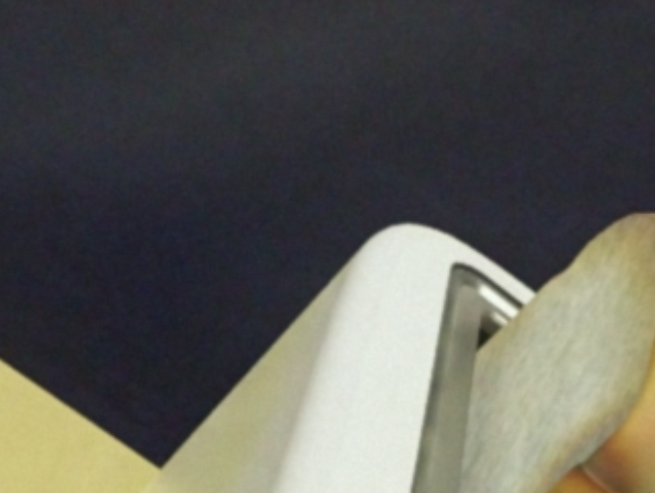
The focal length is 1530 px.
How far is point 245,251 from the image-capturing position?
0.62 metres

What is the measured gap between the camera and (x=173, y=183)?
0.60 meters

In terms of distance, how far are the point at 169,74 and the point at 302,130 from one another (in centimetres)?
5.5

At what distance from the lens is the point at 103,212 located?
0.61m

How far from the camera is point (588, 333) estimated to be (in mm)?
289

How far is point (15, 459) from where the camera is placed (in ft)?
1.54

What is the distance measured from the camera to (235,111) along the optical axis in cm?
58.8

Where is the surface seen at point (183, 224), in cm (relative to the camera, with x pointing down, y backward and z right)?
(-0.9, -61.4, -5.8)

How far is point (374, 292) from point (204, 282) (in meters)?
0.33

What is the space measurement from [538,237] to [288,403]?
0.35 m

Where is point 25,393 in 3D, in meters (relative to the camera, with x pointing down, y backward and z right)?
(0.048, -0.499, -0.100)

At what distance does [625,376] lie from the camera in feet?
0.85

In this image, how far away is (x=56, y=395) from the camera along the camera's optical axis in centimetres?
66.4

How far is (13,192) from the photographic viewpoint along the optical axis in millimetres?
609

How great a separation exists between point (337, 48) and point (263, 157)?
0.173ft

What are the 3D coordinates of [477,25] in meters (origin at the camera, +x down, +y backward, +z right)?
(-0.079, -0.569, 0.054)
